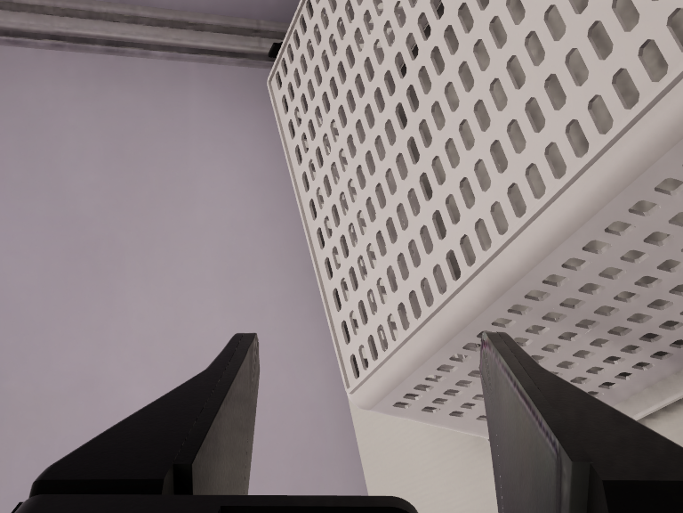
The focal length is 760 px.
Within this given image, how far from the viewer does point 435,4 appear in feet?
1.47

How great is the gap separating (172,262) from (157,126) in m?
0.12

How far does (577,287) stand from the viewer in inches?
9.70

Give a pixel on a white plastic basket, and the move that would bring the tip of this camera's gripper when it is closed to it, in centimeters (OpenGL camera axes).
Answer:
(662, 120), offset (7.1, 6.7, 0.9)

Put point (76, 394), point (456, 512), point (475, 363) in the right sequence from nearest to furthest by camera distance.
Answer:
point (475, 363) → point (456, 512) → point (76, 394)

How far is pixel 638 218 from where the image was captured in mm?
214

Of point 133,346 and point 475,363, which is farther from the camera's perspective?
point 133,346

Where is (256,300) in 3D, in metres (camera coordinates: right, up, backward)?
(-0.067, -0.035, -0.595)

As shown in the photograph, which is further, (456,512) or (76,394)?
(76,394)

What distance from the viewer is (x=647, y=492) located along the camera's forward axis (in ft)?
0.37

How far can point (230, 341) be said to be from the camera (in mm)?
180

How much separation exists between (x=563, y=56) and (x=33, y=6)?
51.4cm

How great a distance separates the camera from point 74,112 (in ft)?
1.98

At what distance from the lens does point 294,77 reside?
390mm

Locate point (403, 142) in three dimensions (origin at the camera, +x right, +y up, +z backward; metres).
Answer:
(0.024, 0.044, -0.293)

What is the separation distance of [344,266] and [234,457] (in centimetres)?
19.0

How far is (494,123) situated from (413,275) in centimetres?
7.2

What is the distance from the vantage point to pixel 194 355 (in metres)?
0.56
